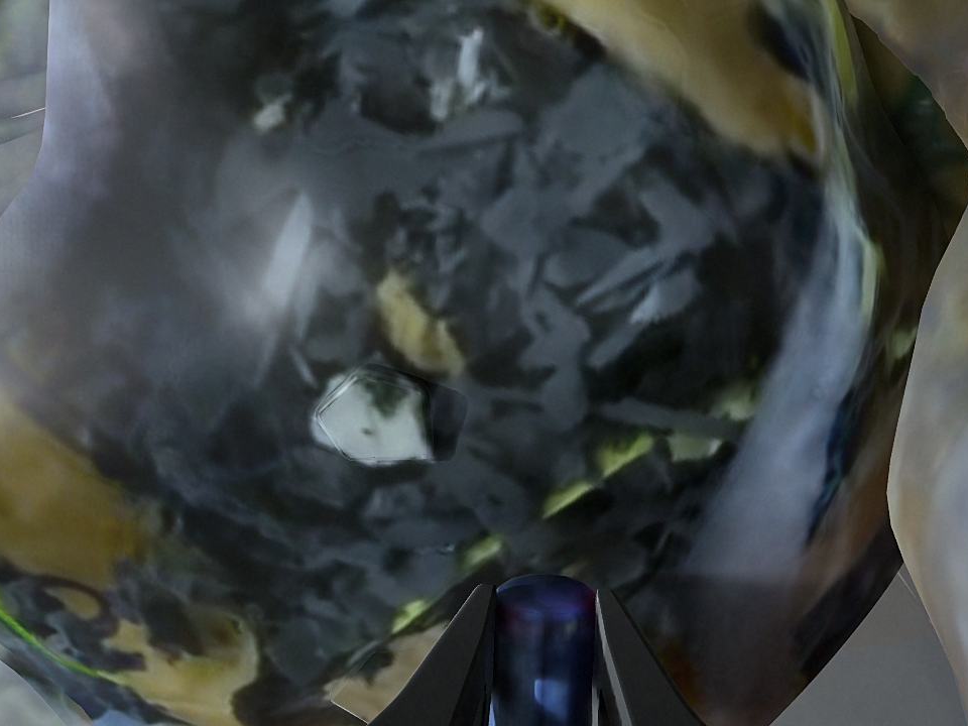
How far forward, along the gripper's axis, is the white fragment from the tips of the jaws in cm?
Answer: That'd be 0.9 cm.
To line the tool tip up with the white fragment, do you move up or down in the image?
Answer: Go up to aim at the white fragment.
Which way must you shift to be aligned with the white fragment: left or right?
Answer: Easy: left.
